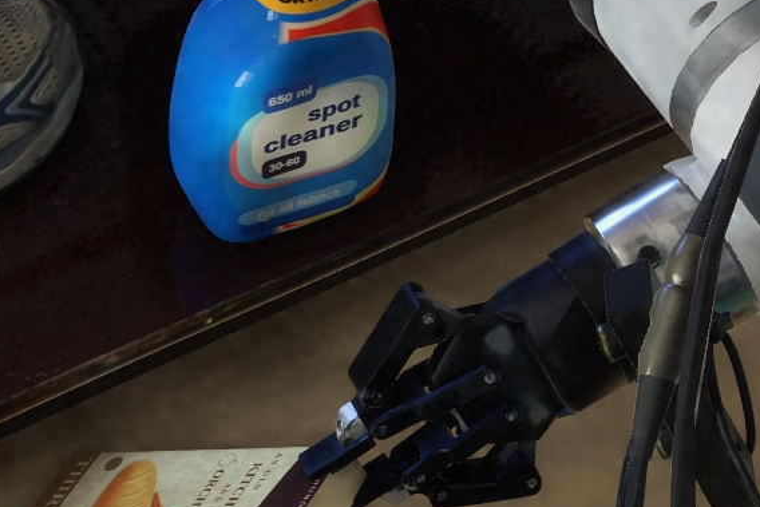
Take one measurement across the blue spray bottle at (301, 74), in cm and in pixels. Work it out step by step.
Physical size ≈ 11.3 cm
Edge pixels: (175, 74), (394, 74)
Apparent size = 394 - 175 = 219 px
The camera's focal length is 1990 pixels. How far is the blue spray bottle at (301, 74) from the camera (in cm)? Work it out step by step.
Distance = focal length × physical size / apparent size = 1990 × 11.3 / 219 = 102.7 cm
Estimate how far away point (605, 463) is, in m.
1.153
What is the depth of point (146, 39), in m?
1.172
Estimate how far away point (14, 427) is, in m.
1.054
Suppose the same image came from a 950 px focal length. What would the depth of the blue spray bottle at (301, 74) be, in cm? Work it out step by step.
Distance = focal length × physical size / apparent size = 950 × 11.3 / 219 = 49.0 cm
